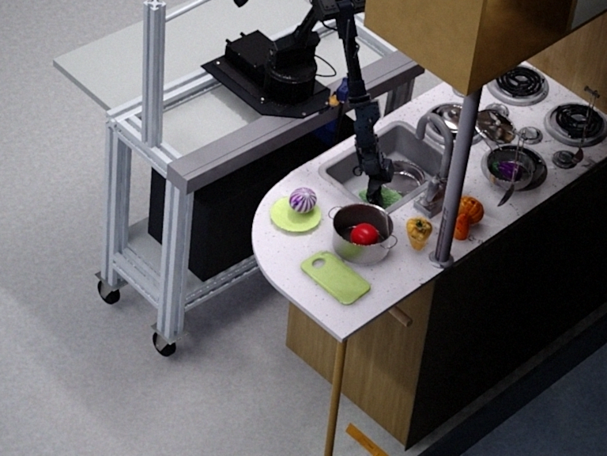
Work out how far the light green cutting board at column 341, row 278 is from the camera's viewpoint.
(a) 6.2m
(b) 3.1m
(c) 12.3m
(d) 24.6m
(b) 3.1m
Say the depth of the spot at column 438, row 406.
(a) 3.5m
(b) 1.9m
(a) 3.5m
Need depth of the yellow bell pepper at column 424, row 230 from the camera.
(a) 3.1m
(b) 0.7m
(c) 1.5m
(a) 3.1m
How far away does the silver pan at column 509, row 153 sit from the point where this was shot?
(a) 1.8m
(b) 3.3m
(b) 3.3m
How far back from the lens is the faucet spout at column 446, row 136?
(a) 3.1m
(b) 31.4m
(c) 14.6m
(d) 6.8m
(a) 3.1m
